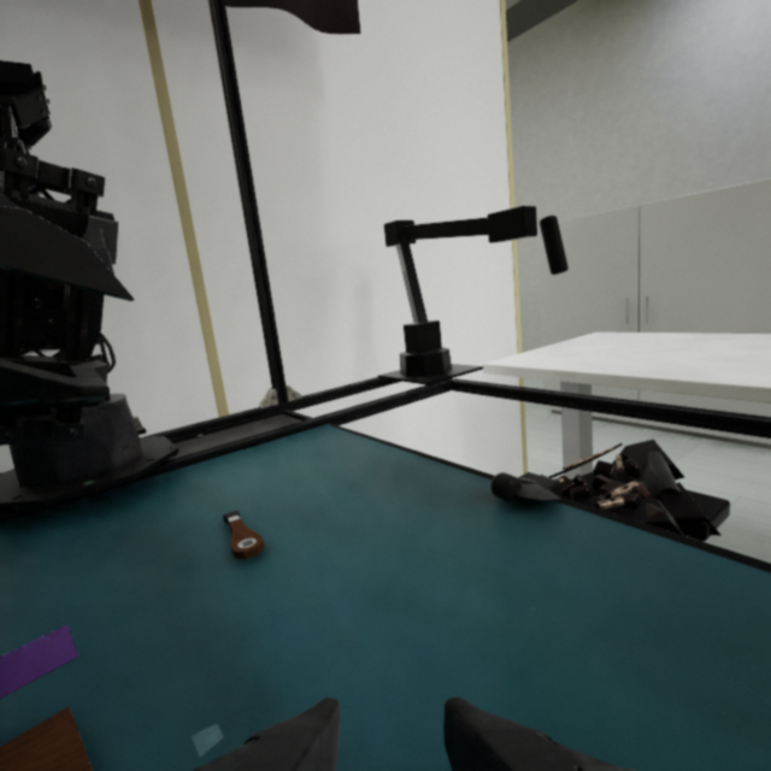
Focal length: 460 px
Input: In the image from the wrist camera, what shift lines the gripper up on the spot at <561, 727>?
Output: Right by 0.079 meters, then down by 0.083 meters.
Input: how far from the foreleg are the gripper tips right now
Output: 0.307 meters.
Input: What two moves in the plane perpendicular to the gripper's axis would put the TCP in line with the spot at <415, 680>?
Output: Right by 0.014 meters, then down by 0.083 meters.
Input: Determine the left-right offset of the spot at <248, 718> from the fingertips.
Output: Left by 0.071 meters.
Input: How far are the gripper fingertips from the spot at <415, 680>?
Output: 0.161 meters.
